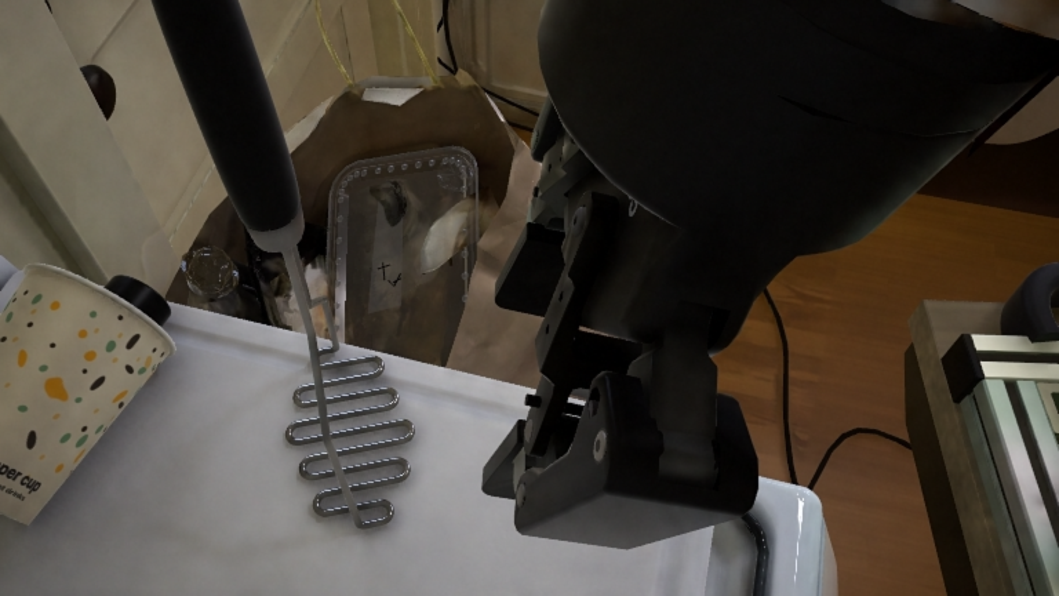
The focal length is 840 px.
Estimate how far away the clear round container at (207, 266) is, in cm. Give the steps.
Actual size ≈ 3.8 cm
Opposite edges: (187, 283), (231, 261)
Size in pixels = √((231 - 187)² + (283 - 261)²) = 49 px
Distance = focal length · actual size / size in pixels = 840 · 3.8 / 49 = 65.1 cm
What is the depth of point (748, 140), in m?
0.119
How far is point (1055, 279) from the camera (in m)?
0.623
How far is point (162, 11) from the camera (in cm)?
22.6
